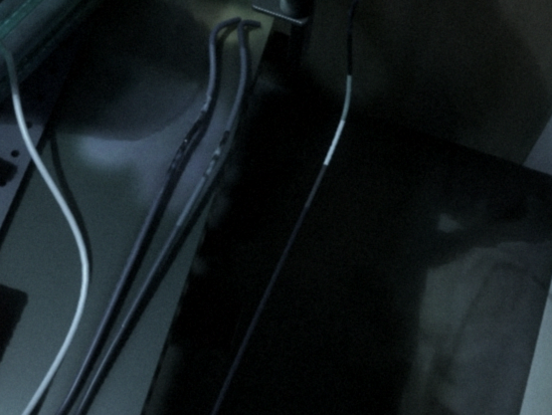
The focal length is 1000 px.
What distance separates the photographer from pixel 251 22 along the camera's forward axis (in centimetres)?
79.5

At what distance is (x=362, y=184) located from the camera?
1.603 m

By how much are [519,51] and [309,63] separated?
34.5 cm

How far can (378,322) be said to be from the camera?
1502 mm

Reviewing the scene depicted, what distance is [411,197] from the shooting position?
5.245 ft

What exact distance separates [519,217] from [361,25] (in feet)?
1.338

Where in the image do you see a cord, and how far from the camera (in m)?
(197, 124), 0.743 m

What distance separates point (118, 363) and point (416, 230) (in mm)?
964

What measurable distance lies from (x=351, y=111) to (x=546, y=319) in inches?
18.07

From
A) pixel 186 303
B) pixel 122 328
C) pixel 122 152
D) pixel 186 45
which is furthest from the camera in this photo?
pixel 186 303

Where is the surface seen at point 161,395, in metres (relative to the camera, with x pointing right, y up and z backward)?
(-0.164, -0.270, -1.432)

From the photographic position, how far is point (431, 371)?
147.4 centimetres

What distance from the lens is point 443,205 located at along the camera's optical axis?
5.236 feet

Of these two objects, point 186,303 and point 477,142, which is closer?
point 186,303

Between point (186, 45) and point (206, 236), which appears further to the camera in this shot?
point (206, 236)

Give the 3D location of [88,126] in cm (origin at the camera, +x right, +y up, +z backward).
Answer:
(-14.2, 6.1, -75.3)

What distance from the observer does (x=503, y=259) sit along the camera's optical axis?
156.1 cm

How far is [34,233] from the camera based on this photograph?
27.95 inches
